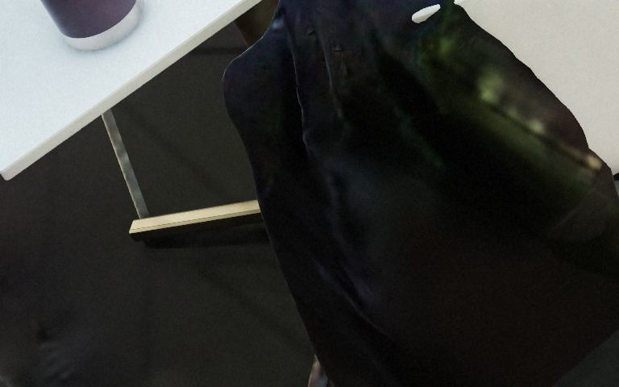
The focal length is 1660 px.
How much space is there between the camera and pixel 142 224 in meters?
2.459

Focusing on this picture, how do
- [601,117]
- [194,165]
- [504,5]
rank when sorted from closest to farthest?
[504,5]
[601,117]
[194,165]

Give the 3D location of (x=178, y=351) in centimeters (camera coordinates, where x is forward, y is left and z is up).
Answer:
(231.0, 18.2, -21.9)

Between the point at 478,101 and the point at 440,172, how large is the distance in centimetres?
7.6

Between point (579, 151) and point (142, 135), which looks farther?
point (142, 135)

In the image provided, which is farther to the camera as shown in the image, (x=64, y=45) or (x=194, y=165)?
(x=194, y=165)

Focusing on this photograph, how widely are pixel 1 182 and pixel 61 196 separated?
0.135 meters

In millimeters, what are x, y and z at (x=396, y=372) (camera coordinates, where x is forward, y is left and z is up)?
(1542, -81, -166)

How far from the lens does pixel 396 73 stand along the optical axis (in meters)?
1.357

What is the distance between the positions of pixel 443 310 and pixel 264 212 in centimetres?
18.8

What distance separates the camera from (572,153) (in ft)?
4.985

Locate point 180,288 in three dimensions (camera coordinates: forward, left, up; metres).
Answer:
(2.392, 0.186, -0.136)

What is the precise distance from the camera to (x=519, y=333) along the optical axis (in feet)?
5.204

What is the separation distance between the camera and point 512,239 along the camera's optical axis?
1528 mm

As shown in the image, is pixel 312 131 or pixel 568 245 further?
pixel 568 245

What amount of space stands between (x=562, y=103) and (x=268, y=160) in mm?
266

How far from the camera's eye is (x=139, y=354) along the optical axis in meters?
2.332

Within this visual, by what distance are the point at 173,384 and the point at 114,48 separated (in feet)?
2.635

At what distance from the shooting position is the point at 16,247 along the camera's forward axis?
2577mm

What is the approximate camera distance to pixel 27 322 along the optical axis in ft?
8.057

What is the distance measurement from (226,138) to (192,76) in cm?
18.1

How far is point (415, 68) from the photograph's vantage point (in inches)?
53.39

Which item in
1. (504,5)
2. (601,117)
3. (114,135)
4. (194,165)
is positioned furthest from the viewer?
(194,165)
